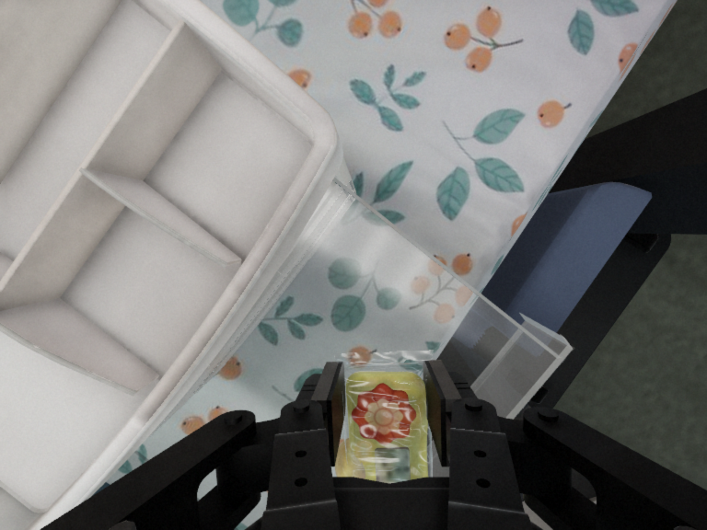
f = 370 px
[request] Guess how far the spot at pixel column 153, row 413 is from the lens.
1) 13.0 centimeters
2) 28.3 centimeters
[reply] 1)
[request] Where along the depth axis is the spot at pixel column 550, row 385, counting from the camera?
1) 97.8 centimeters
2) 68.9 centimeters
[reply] 1)
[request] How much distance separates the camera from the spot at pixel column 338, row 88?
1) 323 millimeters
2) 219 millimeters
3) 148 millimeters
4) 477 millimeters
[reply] 1)
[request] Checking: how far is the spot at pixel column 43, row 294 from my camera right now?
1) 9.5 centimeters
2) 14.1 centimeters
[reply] 2)
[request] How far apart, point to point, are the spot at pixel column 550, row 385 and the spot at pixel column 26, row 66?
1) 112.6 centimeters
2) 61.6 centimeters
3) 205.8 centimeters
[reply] 1)
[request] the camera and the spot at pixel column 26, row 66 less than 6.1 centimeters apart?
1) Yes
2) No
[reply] 2)
